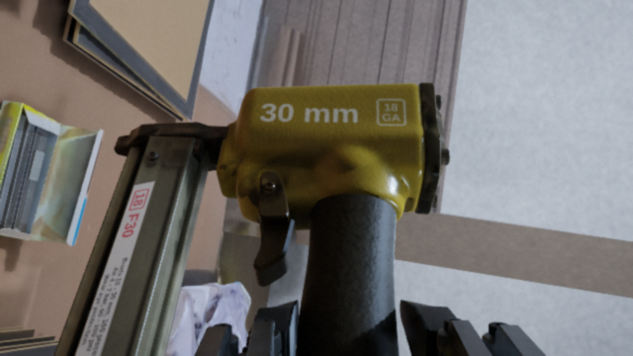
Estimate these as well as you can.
Input: i need the depth for the yellow black nail gun near [307, 166]
Round it.
Output: Looks like 10 inches.
Input: Are the camera and the point at [13, 354] separated by more than 30 inches? True or false?
Output: False.
Input: Less than 40 inches between the lens and the point at [181, 49]? True or false?
Output: True.
Input: How far off is the point at [32, 140] from whoever took this picture? Round it.
Output: Close to 20 inches.
